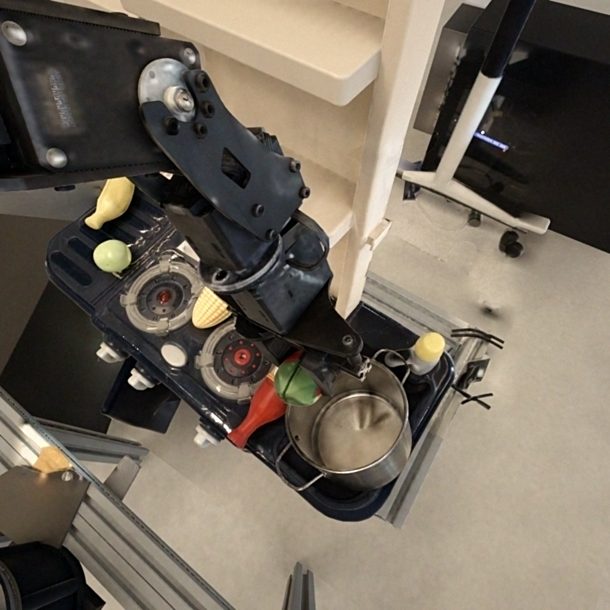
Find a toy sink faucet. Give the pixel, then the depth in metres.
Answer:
(428, 349), 0.293 metres

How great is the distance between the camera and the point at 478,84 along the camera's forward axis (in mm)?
800

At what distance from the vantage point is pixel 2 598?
0.192 meters

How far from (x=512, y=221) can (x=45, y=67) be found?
1.150 meters

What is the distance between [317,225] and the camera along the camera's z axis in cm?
14.4

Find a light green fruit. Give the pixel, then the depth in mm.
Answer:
[114,258], 367 mm

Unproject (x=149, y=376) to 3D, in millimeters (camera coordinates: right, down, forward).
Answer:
(-152, 70, 343)

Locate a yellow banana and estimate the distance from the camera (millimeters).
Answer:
(117,193), 407 millimeters

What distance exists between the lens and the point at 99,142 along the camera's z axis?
0.272 ft

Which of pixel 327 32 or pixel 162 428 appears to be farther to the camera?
pixel 162 428

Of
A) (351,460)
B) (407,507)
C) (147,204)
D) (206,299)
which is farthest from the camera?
(407,507)

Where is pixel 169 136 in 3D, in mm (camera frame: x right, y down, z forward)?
(-35, -43, 90)

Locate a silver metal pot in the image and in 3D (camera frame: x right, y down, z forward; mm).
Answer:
(371,415), at (62, 103, 328)

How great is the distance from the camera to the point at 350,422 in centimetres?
33.0

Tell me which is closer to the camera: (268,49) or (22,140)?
(22,140)

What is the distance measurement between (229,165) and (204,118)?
1.7 cm

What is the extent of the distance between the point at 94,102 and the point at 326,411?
31.1 centimetres

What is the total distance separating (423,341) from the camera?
0.296m

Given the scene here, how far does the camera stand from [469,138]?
2.976 feet

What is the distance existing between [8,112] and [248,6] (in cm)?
12.6

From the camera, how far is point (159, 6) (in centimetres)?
16.0
